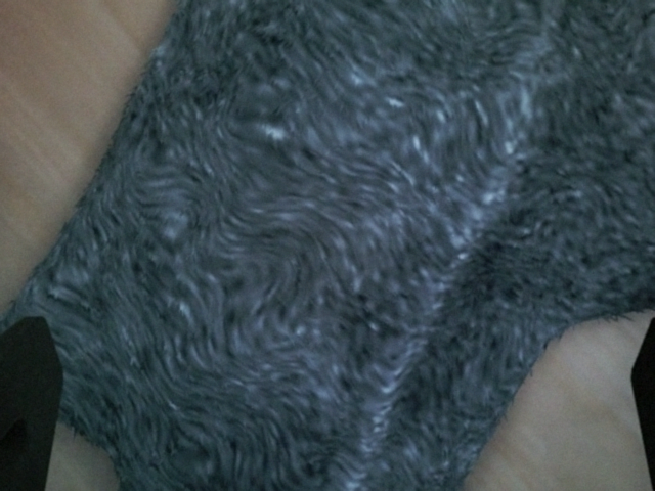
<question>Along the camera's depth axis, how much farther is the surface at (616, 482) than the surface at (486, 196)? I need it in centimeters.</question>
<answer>by 2.4 centimetres</answer>
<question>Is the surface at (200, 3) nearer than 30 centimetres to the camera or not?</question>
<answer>yes</answer>
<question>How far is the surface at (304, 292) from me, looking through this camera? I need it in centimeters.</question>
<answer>The depth is 13.1 centimetres.</answer>
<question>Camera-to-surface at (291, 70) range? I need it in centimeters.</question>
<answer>It's 12.8 centimetres away.</answer>
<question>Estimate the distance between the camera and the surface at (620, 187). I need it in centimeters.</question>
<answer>Around 14.0 centimetres.</answer>
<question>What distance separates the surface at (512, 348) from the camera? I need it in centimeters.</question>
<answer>15.1 centimetres, roughly.</answer>
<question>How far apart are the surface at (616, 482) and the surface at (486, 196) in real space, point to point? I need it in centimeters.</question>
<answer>I get 7.0 centimetres.</answer>
